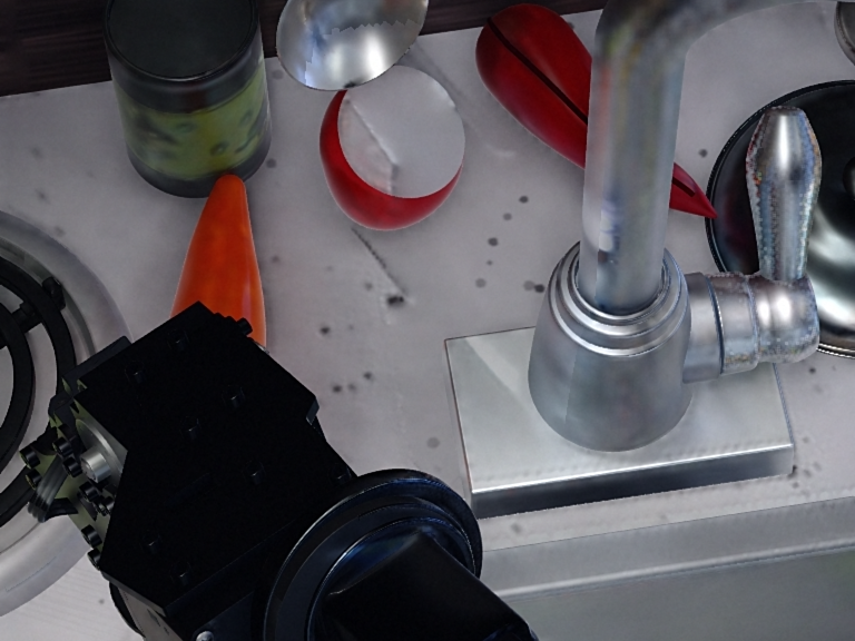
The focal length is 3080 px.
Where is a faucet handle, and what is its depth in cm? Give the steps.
Pixel: (780, 208)
Edge pixels: (760, 361), (764, 112)
Size in pixels = sqrt((764 - 760)^2 + (361 - 112)^2) = 249 px
True size ≈ 6.8 cm
Distance = focal length * true size / size in pixels = 3080 * 6.8 / 249 = 84.1 cm
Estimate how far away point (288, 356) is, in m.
0.893
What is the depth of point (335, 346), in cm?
89.4
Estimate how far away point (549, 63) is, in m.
0.902
